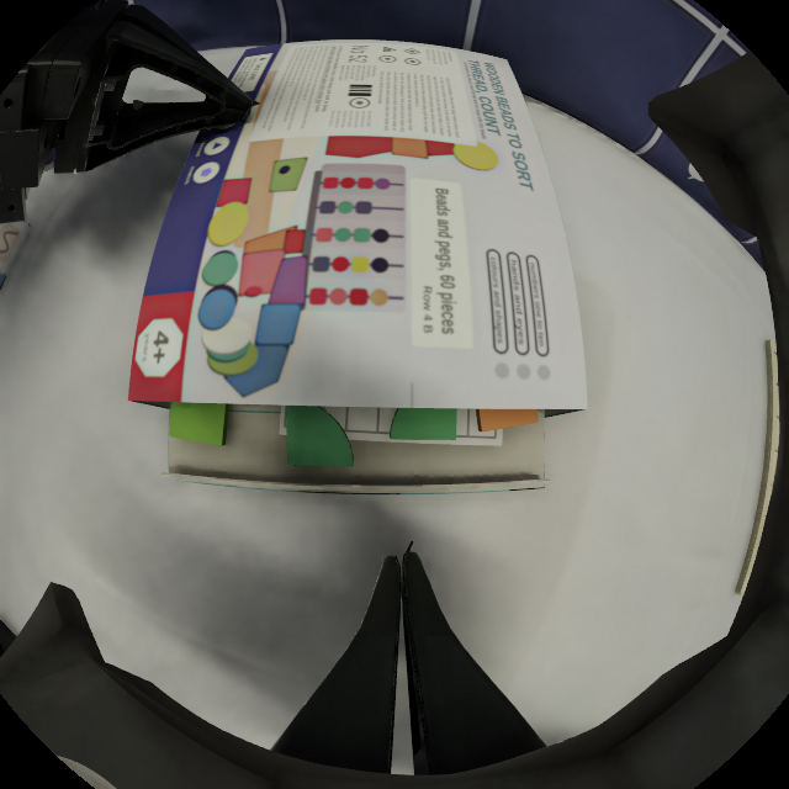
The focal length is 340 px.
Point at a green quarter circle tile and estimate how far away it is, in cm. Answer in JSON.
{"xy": [307, 438], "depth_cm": 12.2}
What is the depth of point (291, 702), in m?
0.116
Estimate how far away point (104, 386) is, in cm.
12.5
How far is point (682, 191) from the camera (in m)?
0.178
